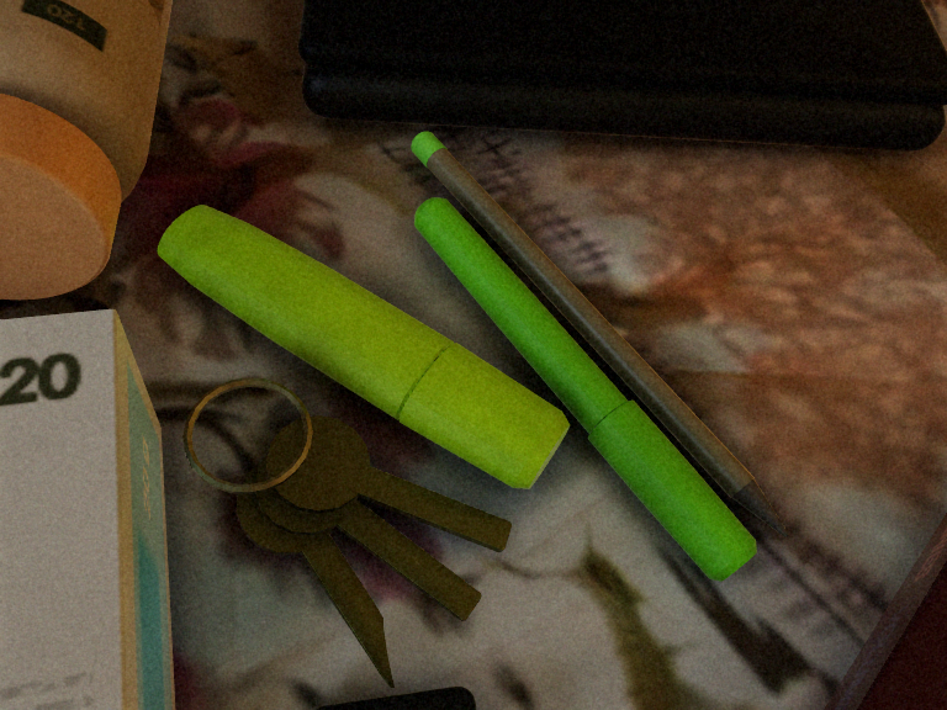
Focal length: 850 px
The physical width of the yellow highlighter located at (348, 312) comes out to 22 mm.
The real-world width of the green pen located at (492, 282) is close to 11 mm.
Taking its longest dimension, the green pen located at (492, 282) measures about 72 mm.
Of the pair the key ring located at (302, 510) and the green pen located at (492, 282), the one farther out is the green pen.
The camera is separated from the slim pen located at (586, 319) by 211 mm.
